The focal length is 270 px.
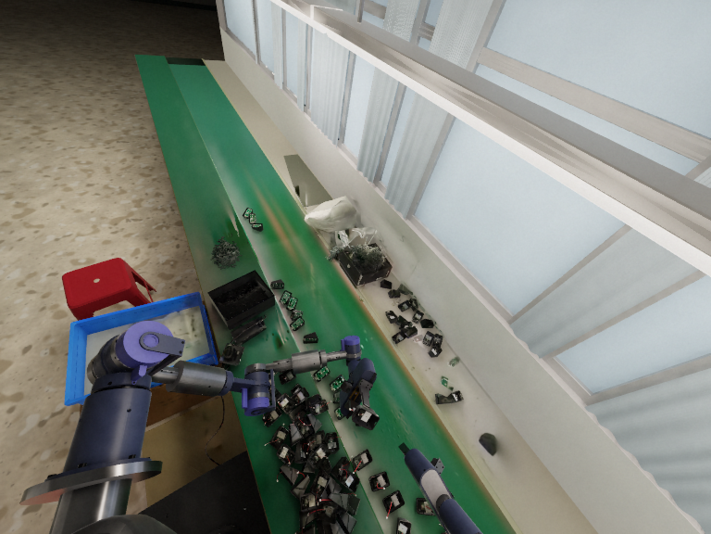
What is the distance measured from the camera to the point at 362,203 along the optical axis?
164.7cm

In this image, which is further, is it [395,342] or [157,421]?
[157,421]

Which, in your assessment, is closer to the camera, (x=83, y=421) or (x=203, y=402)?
(x=83, y=421)

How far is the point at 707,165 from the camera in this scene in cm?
54.3

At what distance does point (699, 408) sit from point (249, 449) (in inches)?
49.76

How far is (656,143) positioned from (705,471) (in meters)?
0.823

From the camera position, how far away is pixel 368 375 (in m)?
0.786

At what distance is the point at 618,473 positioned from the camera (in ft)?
2.730

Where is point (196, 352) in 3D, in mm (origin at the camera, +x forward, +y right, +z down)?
(1339, -799, 431)

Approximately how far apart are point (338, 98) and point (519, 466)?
198.2 cm

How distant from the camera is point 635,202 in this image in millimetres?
265

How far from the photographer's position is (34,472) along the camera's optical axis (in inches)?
51.59

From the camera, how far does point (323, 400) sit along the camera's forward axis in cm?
104.5

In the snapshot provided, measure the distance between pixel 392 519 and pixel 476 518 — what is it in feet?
0.977

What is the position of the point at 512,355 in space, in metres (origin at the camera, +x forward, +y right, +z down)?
(1.039, 0.613, 0.346)

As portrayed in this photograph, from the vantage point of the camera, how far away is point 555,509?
972 millimetres

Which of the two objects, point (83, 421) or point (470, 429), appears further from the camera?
point (470, 429)
